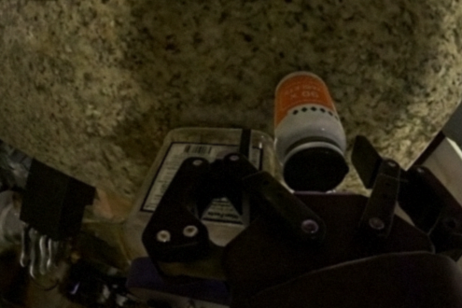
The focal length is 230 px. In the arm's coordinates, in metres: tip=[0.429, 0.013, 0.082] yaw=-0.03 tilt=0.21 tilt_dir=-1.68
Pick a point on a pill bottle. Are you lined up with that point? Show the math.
Pill bottle: at (302, 92)
Where the gripper would land: (296, 99)
Error right in the picture ≈ -0.002 m
Error up in the picture ≈ 0.029 m
Picture right, in the arm's axes = (cos(yaw), sin(yaw)) = (cos(-0.03), sin(-0.03)) = (1.000, -0.030)
Picture up, in the arm's axes = (-sin(yaw), cos(yaw)) = (0.030, 1.000)
Move = error right × picture right + error up × picture up = -0.002 × (1.000, -0.030) + 0.029 × (0.030, 1.000) = (-0.001, 0.029) m
New position = tip + move = (0.429, 0.013) + (-0.001, 0.029) = (0.428, 0.042) m
Distance to move = √((-0.001)² + 0.029²) = 0.029 m
Lined up (within 0.02 m)? 0.029 ≥ 0.02, so no
